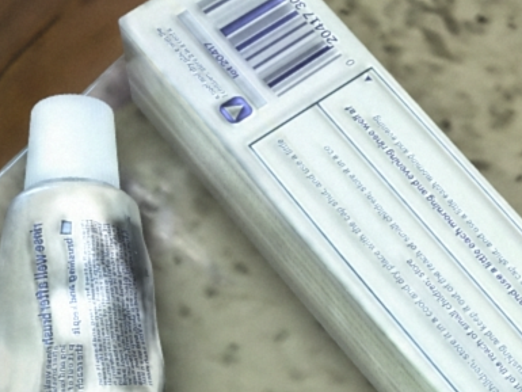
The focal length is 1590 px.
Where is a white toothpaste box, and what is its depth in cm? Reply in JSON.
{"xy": [265, 118], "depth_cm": 29.1}
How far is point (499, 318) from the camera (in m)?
0.28
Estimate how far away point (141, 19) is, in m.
0.30
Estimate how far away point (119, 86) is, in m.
0.33
